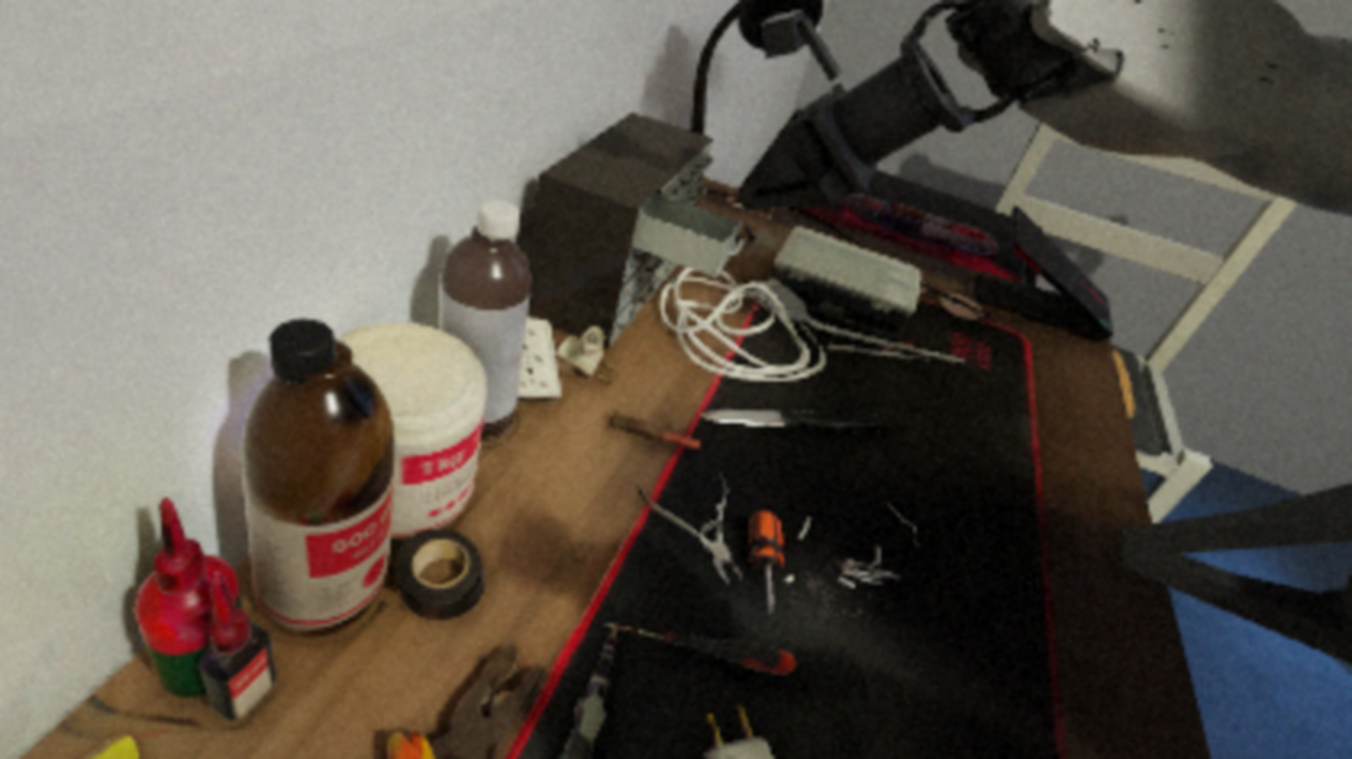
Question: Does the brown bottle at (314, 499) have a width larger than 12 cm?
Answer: no

